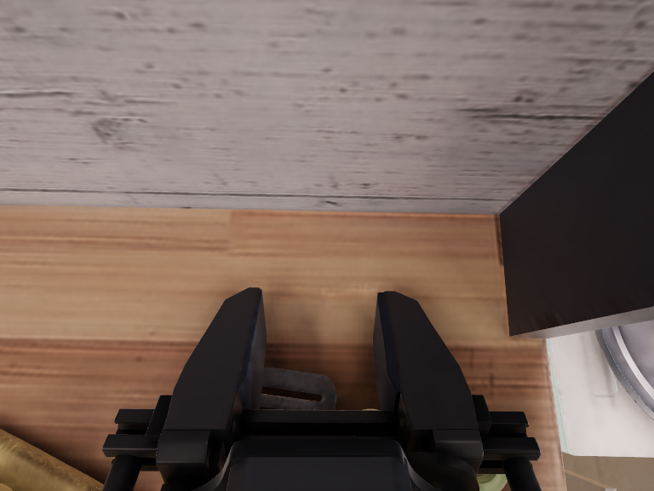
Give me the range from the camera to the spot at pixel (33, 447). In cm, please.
About 13.4 centimetres
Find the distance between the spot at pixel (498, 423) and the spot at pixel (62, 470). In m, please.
About 0.127 metres
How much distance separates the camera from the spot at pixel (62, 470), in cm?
About 13.0 centimetres
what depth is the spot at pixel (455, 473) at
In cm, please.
About 8.5 centimetres
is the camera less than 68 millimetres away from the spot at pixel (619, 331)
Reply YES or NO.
NO
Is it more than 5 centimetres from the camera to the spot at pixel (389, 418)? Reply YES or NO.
YES
